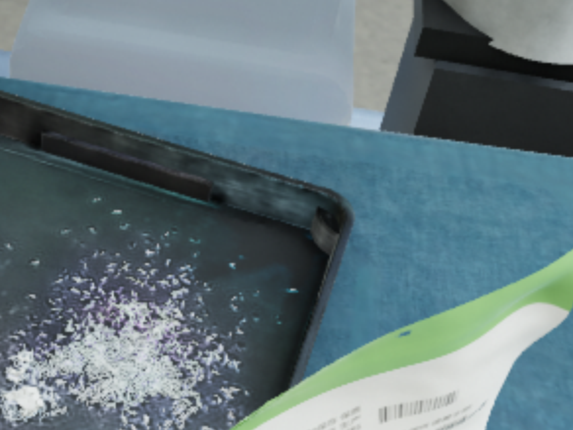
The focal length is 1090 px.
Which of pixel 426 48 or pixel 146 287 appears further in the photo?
pixel 426 48

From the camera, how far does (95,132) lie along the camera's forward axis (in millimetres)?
637

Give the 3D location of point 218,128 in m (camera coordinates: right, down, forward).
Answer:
(-0.044, -0.056, 0.702)

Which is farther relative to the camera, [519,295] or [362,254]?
[362,254]

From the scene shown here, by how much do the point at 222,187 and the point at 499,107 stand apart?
0.26 m

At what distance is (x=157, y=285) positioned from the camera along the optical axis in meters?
0.60

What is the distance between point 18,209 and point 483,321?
32.6 centimetres

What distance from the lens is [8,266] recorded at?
0.59m

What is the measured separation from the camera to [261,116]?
717 mm

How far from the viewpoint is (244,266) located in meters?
0.62

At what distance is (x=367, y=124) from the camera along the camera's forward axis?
4.588 ft

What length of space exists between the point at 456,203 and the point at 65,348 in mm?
267

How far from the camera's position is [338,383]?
0.38 metres

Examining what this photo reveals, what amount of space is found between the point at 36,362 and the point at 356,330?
6.93 inches

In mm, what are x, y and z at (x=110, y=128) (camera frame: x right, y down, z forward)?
(-103, -51, 634)

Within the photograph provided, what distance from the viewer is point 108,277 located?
0.60 meters

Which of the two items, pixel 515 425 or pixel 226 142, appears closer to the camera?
pixel 515 425
